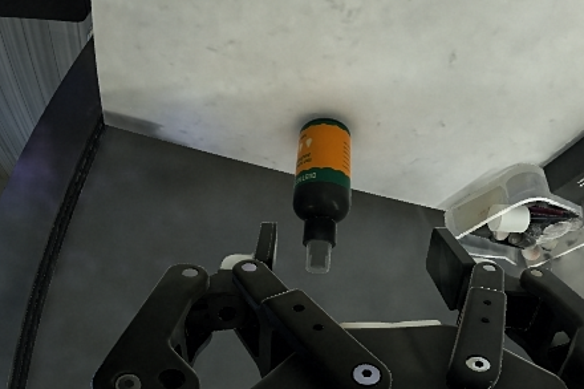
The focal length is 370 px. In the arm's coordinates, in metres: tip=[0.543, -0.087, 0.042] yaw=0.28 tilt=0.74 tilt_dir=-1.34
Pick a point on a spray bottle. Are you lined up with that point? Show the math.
Spray bottle: at (312, 197)
Spot straight below the gripper: (349, 48)
Offset right in the picture ≈ -0.016 m
Offset up in the picture ≈ -0.073 m
Picture right, in the arm's axes = (cos(yaw), sin(yaw)) = (cos(0.28), sin(0.28)) = (0.961, 0.276)
Picture up, in the arm's axes = (-sin(yaw), cos(yaw)) = (-0.276, 0.961)
Move = offset right × picture right + offset up × picture up = -0.016 × (0.961, 0.276) + (-0.073) × (-0.276, 0.961) = (0.005, -0.075) m
Goal = tip + move = (0.543, -0.087) + (0.005, -0.075) = (0.548, -0.162) m
Length of the move = √(0.005² + (-0.075)²) = 0.075 m
Lined up (within 0.02 m)? 0.075 ≥ 0.02, so no
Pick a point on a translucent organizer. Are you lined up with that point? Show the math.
Translucent organizer: at (531, 177)
Spot straight below the gripper: (349, 48)
Offset right in the picture ≈ 0.211 m
Offset up in the picture ≈ -0.112 m
Picture right, in the arm's axes = (cos(yaw), sin(yaw)) = (cos(0.28), sin(0.28)) = (0.961, 0.276)
Picture up, in the arm's axes = (-sin(yaw), cos(yaw)) = (-0.276, 0.961)
Move = offset right × picture right + offset up × picture up = 0.211 × (0.961, 0.276) + (-0.112) × (-0.276, 0.961) = (0.234, -0.049) m
Goal = tip + move = (0.543, -0.087) + (0.234, -0.049) = (0.777, -0.136) m
Length of the move = √(0.234² + (-0.049)²) = 0.239 m
Lined up (within 0.02 m)? 0.239 ≥ 0.02, so no
